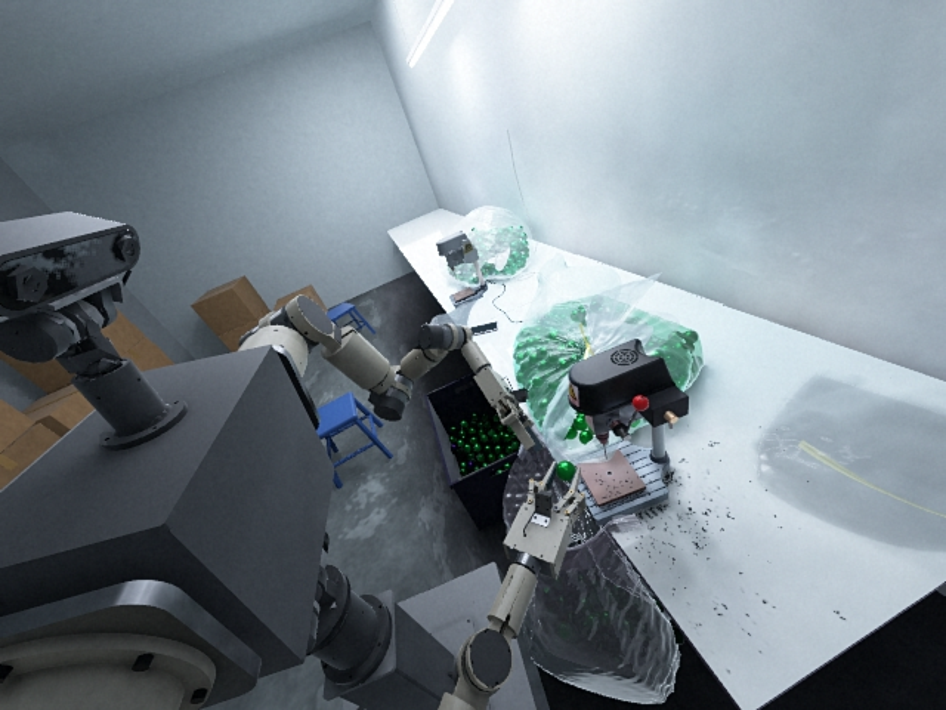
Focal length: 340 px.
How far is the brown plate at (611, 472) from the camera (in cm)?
76.3
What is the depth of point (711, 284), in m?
1.174
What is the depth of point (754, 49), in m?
0.783
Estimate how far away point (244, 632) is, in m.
0.327
